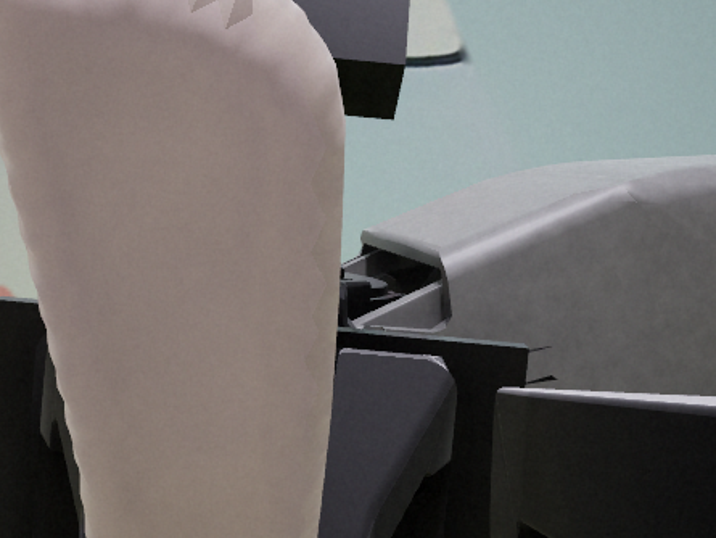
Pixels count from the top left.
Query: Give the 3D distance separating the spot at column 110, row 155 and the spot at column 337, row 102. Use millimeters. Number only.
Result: 19
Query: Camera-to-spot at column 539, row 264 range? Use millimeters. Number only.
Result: 321
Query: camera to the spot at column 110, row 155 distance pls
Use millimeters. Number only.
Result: 93
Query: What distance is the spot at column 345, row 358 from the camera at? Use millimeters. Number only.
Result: 198
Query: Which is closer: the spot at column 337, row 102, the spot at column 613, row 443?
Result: spot at column 613, row 443
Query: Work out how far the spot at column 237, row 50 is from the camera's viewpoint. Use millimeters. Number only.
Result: 90
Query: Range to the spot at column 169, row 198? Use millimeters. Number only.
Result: 95
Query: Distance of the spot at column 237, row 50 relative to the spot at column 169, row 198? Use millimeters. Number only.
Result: 13
